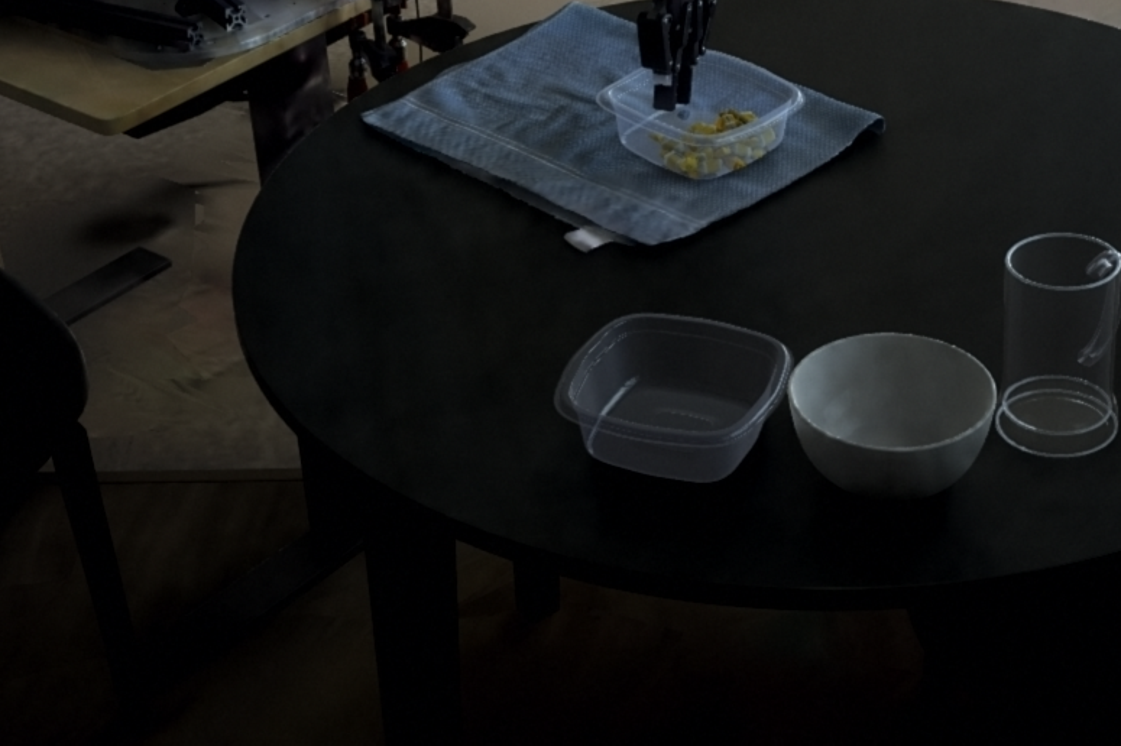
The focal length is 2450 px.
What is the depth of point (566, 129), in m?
2.44
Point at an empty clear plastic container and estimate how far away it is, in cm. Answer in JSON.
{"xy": [690, 415], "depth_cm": 201.6}
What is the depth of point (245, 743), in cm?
281.8
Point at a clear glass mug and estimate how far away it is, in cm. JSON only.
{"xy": [1042, 340], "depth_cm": 189.2}
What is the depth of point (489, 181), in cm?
237.6
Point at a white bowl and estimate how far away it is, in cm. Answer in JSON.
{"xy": [845, 398], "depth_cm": 196.8}
